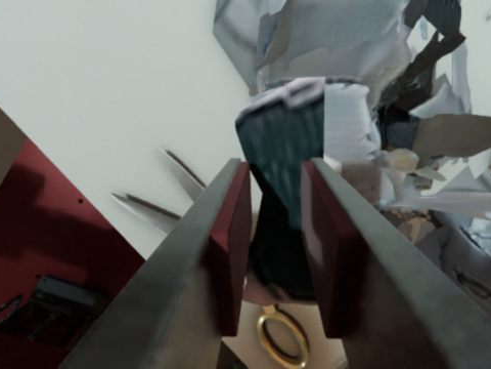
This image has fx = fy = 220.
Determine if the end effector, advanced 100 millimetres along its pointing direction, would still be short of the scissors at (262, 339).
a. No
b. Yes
a.
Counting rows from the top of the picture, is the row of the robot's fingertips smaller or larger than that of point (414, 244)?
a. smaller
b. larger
a.
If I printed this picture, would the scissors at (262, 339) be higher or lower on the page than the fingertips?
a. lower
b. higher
a.
